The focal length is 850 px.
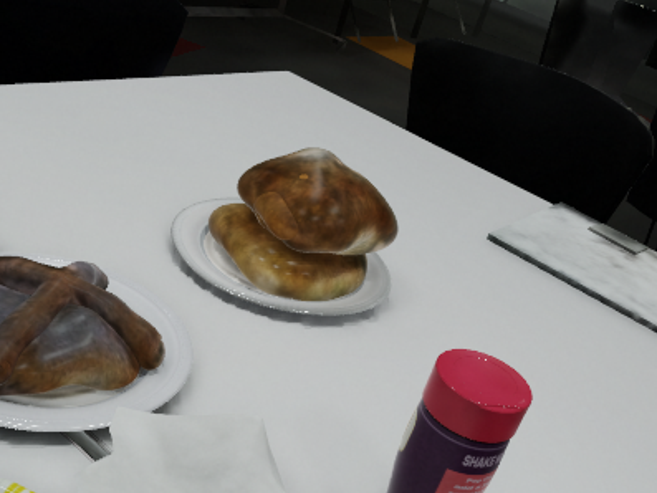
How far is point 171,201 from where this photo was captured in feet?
2.530

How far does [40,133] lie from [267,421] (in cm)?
43.2

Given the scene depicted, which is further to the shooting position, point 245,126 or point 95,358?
point 245,126

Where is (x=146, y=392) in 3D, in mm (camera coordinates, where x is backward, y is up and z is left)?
(-504, -88, 109)

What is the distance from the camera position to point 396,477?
43.3 centimetres

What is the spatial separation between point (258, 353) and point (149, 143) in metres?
0.358

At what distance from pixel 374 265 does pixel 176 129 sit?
30.7 centimetres

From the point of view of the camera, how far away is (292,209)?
648mm

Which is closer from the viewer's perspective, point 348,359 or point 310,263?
point 348,359

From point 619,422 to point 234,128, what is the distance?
54.1cm

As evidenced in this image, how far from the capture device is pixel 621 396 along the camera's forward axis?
27.24 inches

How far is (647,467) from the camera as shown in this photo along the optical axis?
2.000 feet

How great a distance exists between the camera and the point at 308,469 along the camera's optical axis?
500 mm

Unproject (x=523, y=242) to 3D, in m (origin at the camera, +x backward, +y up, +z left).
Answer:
(-0.911, 0.003, -0.205)

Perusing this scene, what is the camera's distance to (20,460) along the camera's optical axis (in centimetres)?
43.9

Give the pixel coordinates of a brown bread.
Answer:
[43, 308]

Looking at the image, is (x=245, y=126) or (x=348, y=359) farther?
(x=245, y=126)

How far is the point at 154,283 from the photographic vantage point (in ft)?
2.090
